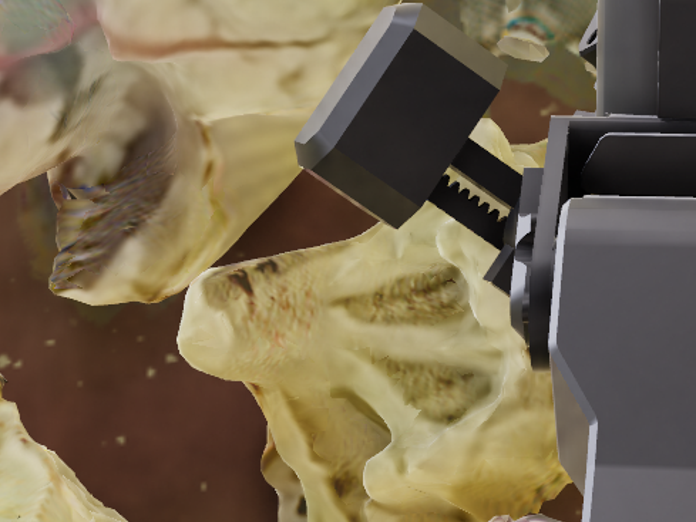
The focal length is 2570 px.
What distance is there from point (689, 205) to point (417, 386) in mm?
253

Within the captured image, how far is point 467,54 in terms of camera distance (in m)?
0.785

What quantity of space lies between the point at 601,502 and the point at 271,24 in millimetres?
349

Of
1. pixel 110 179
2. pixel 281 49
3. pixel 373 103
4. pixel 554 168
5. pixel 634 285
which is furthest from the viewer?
pixel 110 179

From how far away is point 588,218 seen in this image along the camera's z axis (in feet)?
2.089

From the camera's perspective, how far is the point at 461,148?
31.12 inches

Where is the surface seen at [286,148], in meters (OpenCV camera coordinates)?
(-0.023, -0.042, 0.958)

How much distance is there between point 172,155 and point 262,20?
0.091 metres

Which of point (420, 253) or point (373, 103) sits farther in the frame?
point (420, 253)

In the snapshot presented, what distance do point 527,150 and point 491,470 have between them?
5.77 inches

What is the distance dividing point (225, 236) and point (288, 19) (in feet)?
0.326

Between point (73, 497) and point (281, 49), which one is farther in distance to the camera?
point (281, 49)

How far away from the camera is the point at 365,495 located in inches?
35.20

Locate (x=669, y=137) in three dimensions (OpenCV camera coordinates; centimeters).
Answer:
(8.4, -3.2, 66.8)

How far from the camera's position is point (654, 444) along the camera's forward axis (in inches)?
23.55

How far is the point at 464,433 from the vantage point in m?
0.859

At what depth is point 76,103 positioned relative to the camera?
3.065ft

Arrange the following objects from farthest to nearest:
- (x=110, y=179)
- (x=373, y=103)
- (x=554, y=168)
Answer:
(x=110, y=179) → (x=373, y=103) → (x=554, y=168)

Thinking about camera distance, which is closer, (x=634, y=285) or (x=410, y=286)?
(x=634, y=285)

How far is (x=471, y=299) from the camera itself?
0.864 metres

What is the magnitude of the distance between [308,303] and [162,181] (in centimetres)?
11.1

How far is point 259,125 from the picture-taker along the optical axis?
3.123ft

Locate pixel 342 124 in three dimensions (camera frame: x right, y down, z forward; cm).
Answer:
(-0.2, -4.1, 77.7)
